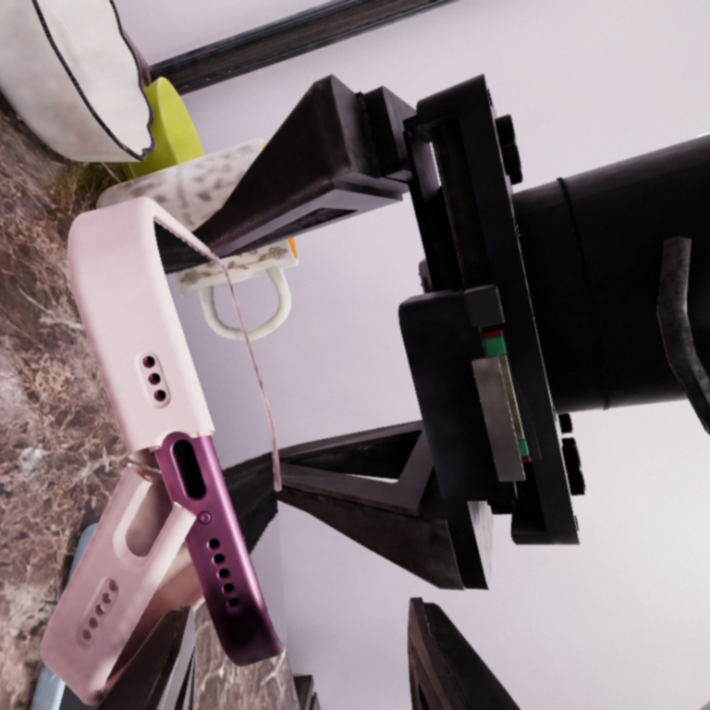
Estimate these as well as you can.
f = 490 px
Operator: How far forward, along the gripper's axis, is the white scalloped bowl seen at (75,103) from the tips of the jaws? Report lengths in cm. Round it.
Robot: about 22 cm
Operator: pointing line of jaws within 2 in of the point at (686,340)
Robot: no
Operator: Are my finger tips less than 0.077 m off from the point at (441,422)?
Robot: yes
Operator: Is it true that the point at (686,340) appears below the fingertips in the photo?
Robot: no
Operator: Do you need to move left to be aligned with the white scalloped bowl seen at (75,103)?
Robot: yes
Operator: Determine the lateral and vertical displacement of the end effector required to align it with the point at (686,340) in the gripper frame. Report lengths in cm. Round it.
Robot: 6 cm to the right, 6 cm up
